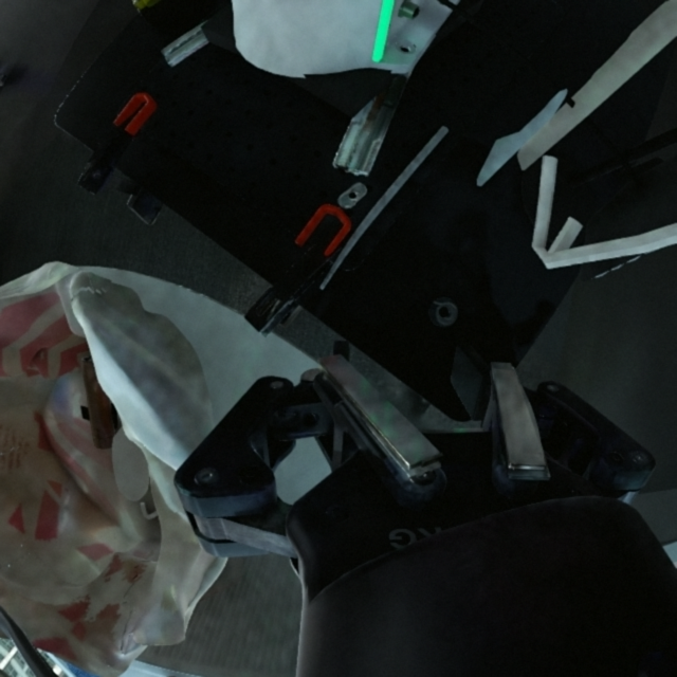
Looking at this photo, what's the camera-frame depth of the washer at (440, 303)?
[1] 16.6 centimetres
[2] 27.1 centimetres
2
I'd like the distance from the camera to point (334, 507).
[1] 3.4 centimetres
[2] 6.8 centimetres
2
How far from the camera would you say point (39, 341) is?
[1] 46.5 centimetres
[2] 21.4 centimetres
2
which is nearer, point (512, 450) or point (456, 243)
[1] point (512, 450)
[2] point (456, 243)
1
